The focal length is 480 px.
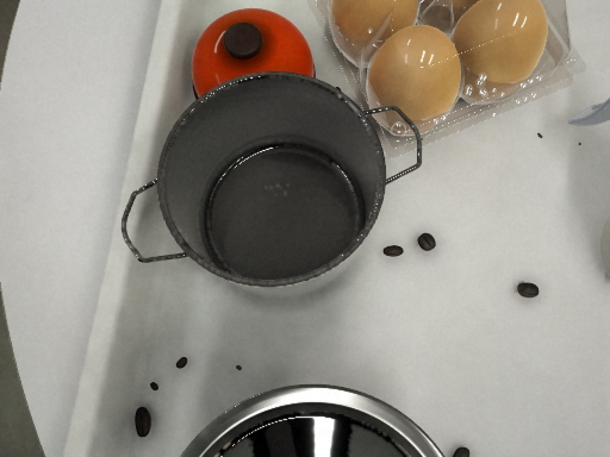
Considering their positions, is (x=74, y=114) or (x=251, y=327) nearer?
(x=251, y=327)

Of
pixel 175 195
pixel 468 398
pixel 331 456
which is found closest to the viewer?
pixel 331 456

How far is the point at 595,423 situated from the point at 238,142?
0.741 ft

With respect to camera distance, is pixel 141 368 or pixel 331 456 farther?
pixel 141 368

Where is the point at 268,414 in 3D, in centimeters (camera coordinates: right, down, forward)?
(-1.1, 5.9, 15.0)

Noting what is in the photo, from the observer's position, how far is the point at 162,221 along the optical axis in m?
0.254

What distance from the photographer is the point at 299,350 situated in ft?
0.794

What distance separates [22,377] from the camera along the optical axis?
248 mm

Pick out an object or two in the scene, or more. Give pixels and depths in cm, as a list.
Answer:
- clear jug (601, 110): 21.5 cm
- coffee bean (142, 419): 23.1 cm
- steel pot (261, 218): 26.0 cm

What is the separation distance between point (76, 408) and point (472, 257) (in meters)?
0.204

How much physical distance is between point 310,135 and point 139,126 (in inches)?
3.51

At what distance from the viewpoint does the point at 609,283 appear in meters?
0.245

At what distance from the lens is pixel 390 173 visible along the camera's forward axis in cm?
26.5

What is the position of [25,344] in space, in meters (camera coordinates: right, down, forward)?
(-0.148, 0.062, 0.253)

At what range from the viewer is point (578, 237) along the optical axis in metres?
0.252

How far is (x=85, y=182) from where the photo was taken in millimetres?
275

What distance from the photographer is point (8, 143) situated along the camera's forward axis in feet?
0.930

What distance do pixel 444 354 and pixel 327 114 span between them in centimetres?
13.2
